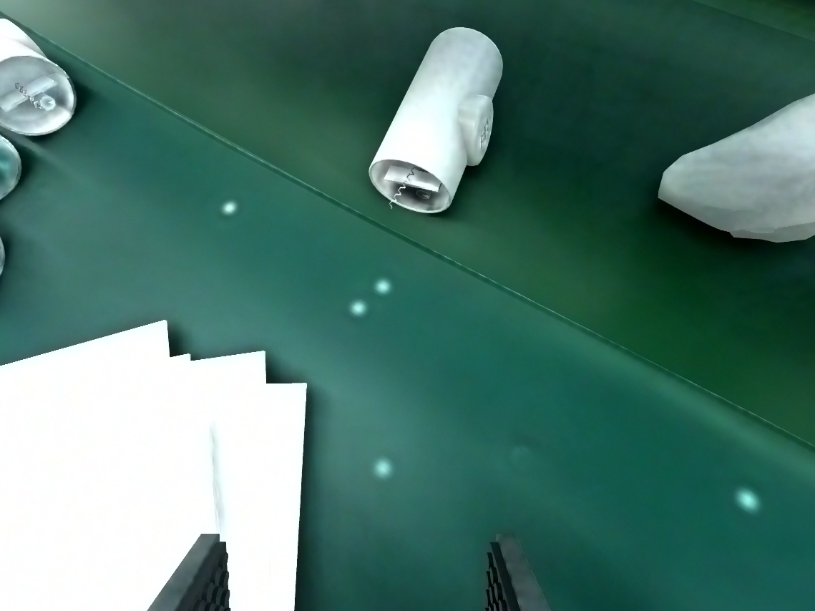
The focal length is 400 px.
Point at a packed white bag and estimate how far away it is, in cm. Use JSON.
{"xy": [790, 148], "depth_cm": 15.3}
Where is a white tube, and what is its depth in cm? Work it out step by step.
Position in the image: (438, 94)
Opposite edges: (403, 207), (488, 38)
Size in the image = √((488 − 403)² + (207 − 38)²) = 189 px
True size ≈ 9.9 cm
Distance from the camera = focal length × true size ÷ size in the image = 400 × 9.9 ÷ 189 = 21.0 cm
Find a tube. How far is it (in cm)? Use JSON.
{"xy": [24, 100], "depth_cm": 22.1}
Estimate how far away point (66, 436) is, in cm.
16.0
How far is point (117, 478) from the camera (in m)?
0.146
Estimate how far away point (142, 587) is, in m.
0.134
